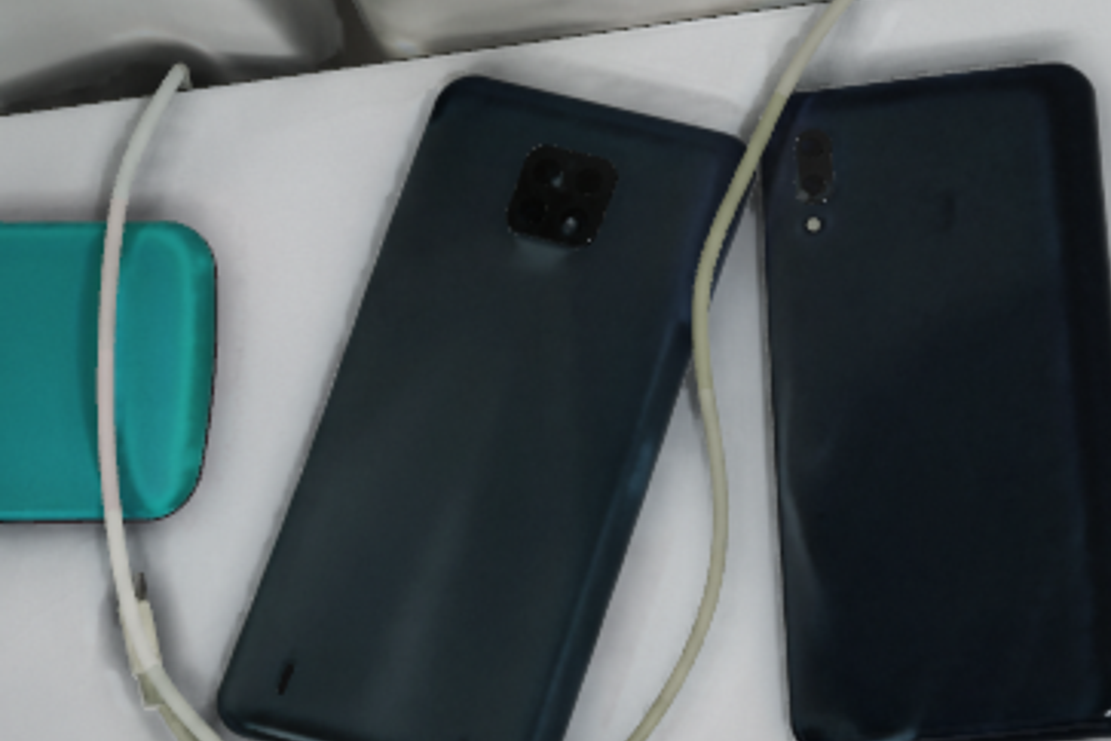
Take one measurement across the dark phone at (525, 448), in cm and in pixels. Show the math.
Real span ≈ 7.8 cm
Edge pixels: (331, 383), (648, 489)
Span in the image = sqrt((648 - 331)^2 + (489 - 383)^2) = 334 px
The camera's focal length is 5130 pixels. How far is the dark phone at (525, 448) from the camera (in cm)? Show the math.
Distance = focal length * real span / span in the image = 5130 * 7.8 / 334 = 119.8 cm
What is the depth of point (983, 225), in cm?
117.4
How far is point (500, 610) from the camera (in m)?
1.156
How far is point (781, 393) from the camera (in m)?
1.168
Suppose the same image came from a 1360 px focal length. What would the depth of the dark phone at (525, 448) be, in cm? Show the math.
Distance = focal length * real span / span in the image = 1360 * 7.8 / 334 = 31.8 cm
